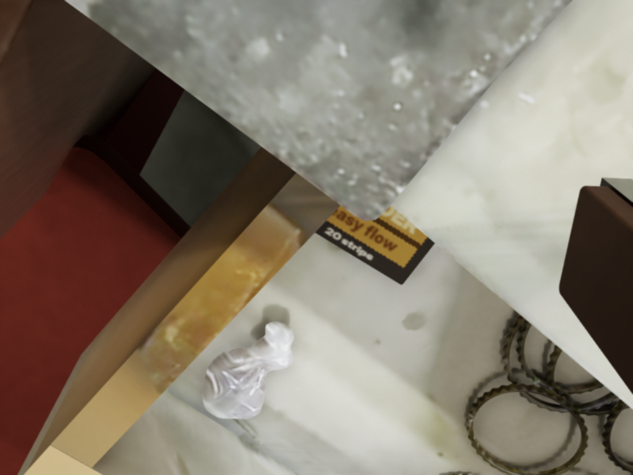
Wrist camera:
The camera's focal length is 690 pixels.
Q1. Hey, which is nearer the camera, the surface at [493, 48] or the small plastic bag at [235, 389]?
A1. the surface at [493, 48]

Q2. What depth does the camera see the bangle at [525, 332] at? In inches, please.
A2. 13.8 inches

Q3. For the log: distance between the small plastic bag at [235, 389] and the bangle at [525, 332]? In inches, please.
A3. 5.9 inches

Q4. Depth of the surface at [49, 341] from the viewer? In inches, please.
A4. 22.6 inches

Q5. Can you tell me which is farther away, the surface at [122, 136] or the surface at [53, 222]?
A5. the surface at [122, 136]

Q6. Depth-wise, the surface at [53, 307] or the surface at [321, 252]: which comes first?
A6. the surface at [321, 252]

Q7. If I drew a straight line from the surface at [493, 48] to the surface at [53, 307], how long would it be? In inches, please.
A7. 19.5 inches

